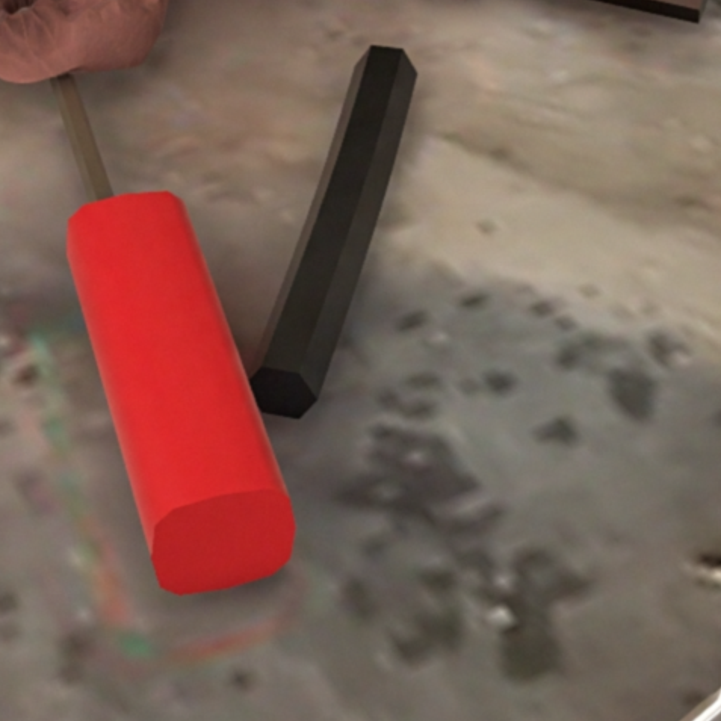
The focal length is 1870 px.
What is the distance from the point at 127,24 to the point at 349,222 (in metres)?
0.076

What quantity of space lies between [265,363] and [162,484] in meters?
0.044

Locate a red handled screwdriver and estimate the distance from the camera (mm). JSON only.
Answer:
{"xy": [206, 498], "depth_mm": 296}

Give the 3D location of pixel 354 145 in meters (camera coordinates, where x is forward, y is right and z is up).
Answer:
(0.381, -0.001, 0.044)

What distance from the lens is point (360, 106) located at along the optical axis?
39.0 cm

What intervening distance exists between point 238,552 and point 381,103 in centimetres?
12.2

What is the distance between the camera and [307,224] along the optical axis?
1.211ft

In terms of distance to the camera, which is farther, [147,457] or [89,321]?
[89,321]

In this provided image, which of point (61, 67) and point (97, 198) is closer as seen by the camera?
point (97, 198)

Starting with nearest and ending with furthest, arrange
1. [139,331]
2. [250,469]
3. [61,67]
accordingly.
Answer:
[250,469] → [139,331] → [61,67]

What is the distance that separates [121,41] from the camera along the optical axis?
40.3 centimetres

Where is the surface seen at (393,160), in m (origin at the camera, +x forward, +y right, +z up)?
(0.387, 0.007, 0.041)

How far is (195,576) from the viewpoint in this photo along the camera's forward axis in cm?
30.8

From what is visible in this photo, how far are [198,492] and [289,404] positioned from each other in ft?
0.157

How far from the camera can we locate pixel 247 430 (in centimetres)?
30.7

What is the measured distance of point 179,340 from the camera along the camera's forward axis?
320 millimetres

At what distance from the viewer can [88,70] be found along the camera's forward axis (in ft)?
1.325

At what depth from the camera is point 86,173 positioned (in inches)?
14.89
